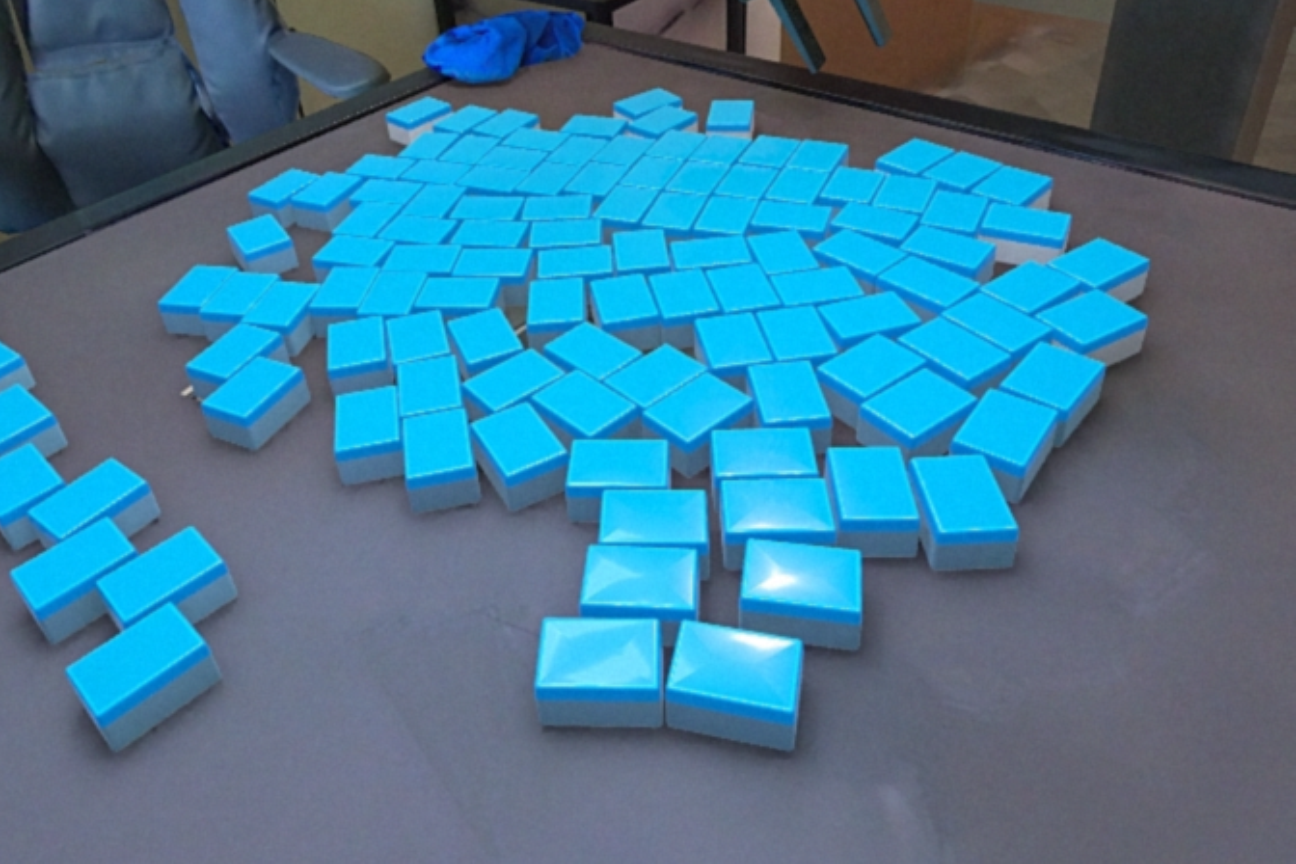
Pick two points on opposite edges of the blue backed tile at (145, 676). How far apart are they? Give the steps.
Real size ≈ 4.3 cm
Edge pixels: (117, 634), (171, 714)
Size in the image = √((171 - 117)² + (714 - 634)²) = 97 px
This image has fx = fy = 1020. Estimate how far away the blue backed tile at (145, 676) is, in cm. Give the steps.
Distance = focal length × real size / size in the image = 1020 × 4.3 / 97 = 45.2 cm
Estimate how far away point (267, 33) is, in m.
1.540
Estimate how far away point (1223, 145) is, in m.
1.024
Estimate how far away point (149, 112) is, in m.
1.494
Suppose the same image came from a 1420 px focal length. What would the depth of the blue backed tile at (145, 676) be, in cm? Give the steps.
Distance = focal length × real size / size in the image = 1420 × 4.3 / 97 = 62.9 cm
